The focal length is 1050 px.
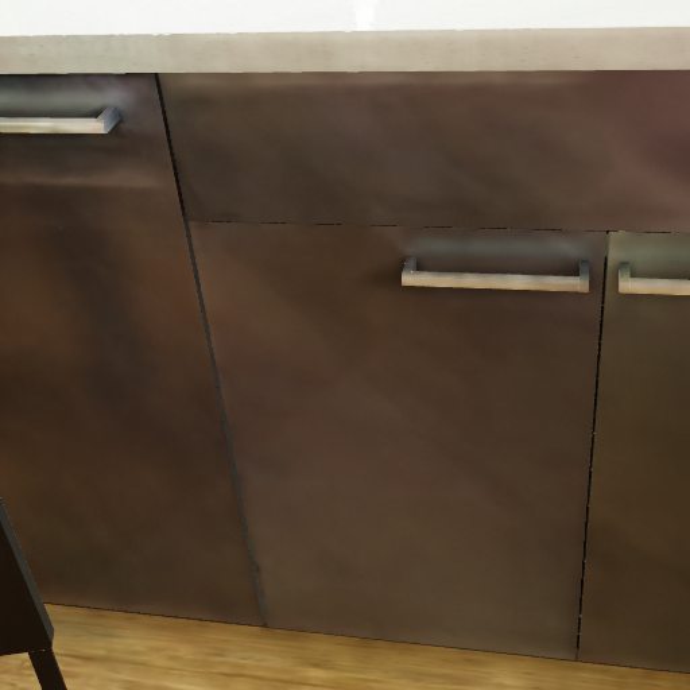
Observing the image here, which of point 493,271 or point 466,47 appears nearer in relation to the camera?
point 466,47

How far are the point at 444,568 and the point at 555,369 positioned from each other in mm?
329

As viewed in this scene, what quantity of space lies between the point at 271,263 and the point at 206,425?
0.793 feet

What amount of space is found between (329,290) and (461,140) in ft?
0.694

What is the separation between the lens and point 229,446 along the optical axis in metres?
1.210

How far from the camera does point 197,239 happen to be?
1.042 m

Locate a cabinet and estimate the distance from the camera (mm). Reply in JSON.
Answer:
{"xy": [435, 375], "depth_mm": 1084}

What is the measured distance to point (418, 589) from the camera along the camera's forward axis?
4.220 ft

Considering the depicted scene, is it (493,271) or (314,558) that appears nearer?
(493,271)

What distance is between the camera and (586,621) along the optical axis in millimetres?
1261

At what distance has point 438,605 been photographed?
1297mm

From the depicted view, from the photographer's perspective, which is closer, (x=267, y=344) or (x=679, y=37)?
(x=679, y=37)

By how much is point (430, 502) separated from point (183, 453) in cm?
29.1

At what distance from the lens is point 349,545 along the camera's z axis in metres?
1.263

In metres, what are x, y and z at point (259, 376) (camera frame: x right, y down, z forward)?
(-0.092, 0.034, 1.133)

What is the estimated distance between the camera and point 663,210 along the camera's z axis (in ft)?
3.035

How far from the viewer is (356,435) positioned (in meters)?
1.156

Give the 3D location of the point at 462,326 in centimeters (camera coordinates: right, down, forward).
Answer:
(11.7, -1.8, 104.1)
